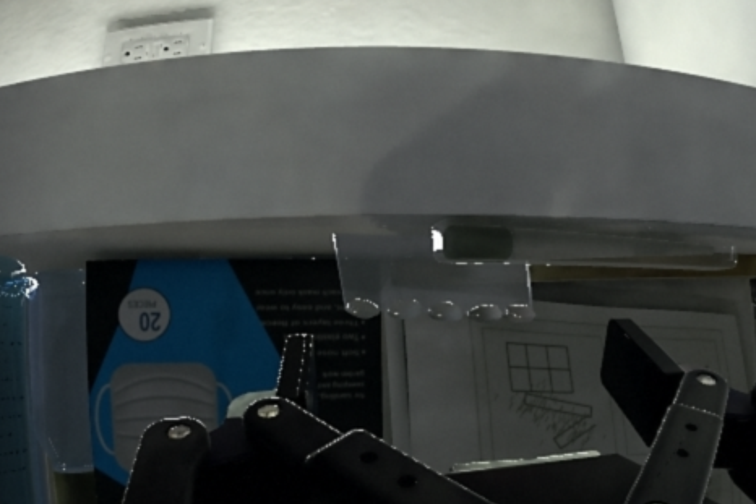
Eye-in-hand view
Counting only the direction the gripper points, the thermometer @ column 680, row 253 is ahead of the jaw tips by 2.8 cm.
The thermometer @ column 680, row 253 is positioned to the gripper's right.
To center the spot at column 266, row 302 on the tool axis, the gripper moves 6.7 cm to the left and 1.6 cm down.
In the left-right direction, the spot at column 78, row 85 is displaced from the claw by 12.5 cm to the left.
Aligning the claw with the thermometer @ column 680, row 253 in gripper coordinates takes 9.4 cm to the right and 2.1 cm up.
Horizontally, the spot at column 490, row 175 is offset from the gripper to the right.
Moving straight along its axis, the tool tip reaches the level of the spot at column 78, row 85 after 3.4 cm.
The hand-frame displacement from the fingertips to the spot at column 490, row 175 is 1.1 cm to the right, 4.7 cm up and 1.5 cm forward.
